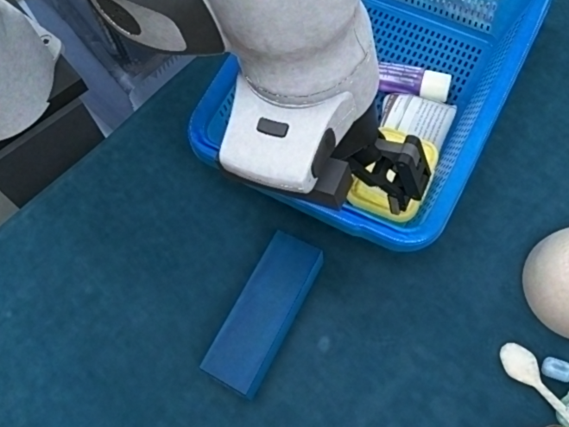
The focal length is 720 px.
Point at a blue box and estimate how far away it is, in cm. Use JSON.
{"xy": [251, 336], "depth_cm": 68.6}
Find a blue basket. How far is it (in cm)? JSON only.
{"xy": [464, 143], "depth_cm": 69.5}
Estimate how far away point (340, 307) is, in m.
0.734
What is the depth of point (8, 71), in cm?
76.1
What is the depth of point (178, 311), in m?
0.740
